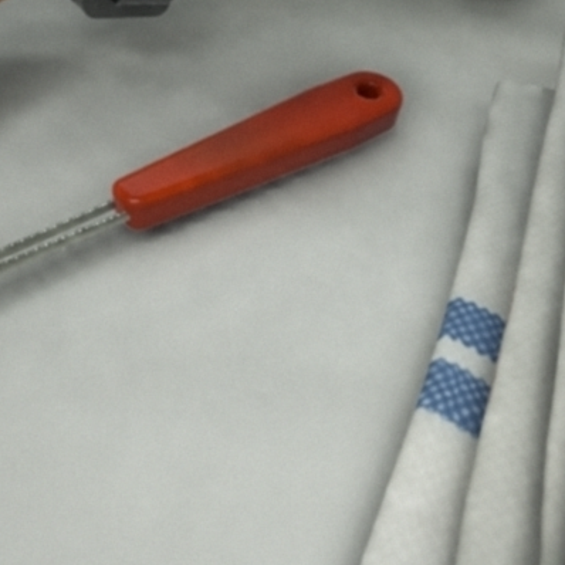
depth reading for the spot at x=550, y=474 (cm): 7.2
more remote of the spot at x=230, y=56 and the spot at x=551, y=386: spot at x=230, y=56
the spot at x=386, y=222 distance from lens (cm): 14.5
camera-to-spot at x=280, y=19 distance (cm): 18.8
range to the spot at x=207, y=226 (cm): 14.0
